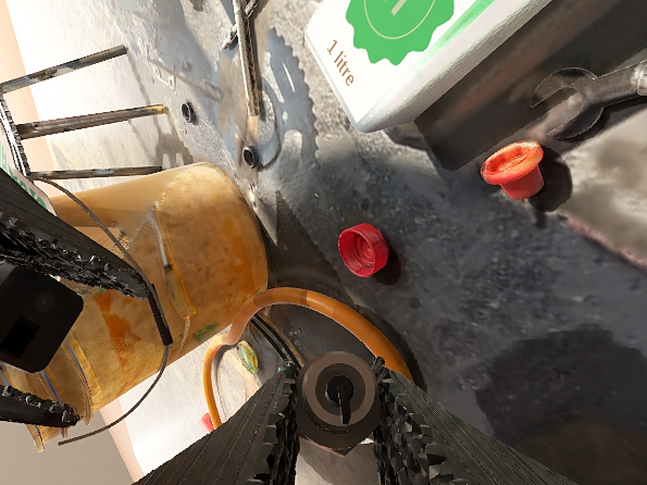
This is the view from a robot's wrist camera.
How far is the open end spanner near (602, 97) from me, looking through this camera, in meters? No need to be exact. 0.20 m
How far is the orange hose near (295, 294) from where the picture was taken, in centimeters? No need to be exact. 40 cm
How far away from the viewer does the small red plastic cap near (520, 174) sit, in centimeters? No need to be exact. 22 cm
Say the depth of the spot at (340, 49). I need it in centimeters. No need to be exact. 24 cm
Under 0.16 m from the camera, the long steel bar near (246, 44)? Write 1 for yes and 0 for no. 0
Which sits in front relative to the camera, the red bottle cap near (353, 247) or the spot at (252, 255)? The red bottle cap near (353, 247)
